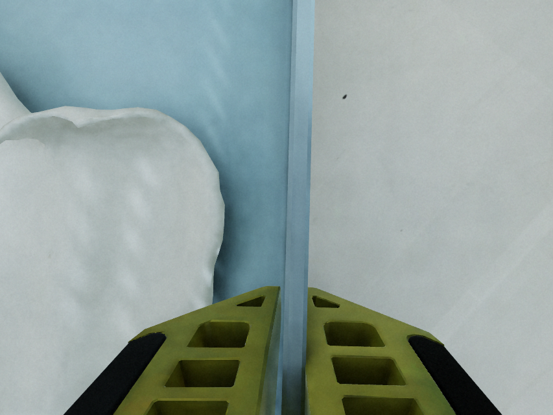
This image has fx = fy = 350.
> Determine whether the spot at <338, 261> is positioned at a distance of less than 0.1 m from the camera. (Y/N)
N
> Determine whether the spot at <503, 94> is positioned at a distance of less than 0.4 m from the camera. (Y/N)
Y
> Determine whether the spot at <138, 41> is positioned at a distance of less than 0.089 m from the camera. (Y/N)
N
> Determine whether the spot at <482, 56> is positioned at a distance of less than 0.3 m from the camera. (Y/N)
Y
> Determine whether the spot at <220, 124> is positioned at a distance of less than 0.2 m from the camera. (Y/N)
Y
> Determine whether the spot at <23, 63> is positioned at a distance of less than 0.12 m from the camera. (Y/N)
N
